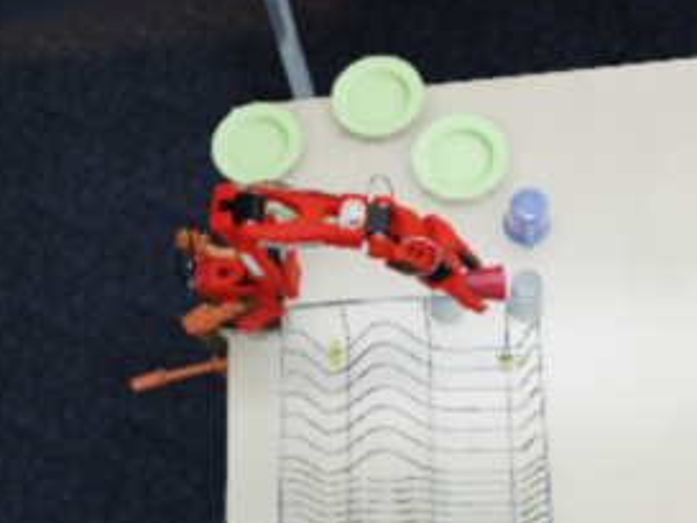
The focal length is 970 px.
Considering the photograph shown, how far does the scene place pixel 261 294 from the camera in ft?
4.02

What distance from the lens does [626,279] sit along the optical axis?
1.23 metres

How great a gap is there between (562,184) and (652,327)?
222 mm

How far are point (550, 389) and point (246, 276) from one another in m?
0.40

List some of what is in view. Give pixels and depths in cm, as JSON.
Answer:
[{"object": "purple mug", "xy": [529, 230], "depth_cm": 122.1}, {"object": "green plate", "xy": [368, 110], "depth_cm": 137.5}]

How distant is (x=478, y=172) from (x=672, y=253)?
26.7cm

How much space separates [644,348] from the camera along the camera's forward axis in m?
1.20

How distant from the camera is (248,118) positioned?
1.38m

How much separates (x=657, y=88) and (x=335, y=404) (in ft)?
1.97

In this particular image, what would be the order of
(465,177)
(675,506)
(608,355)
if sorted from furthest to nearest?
(465,177)
(608,355)
(675,506)

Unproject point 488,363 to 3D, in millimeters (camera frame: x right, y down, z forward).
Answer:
(175, 128, 1211)

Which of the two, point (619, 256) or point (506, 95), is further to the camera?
point (506, 95)

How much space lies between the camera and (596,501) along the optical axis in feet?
3.70

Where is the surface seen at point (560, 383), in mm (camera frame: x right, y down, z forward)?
(258, 150, 1190)

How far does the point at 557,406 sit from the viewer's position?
117.9 centimetres

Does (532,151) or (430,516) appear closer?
(430,516)

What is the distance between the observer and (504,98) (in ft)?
4.46

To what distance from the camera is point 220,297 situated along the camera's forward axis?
120.5cm
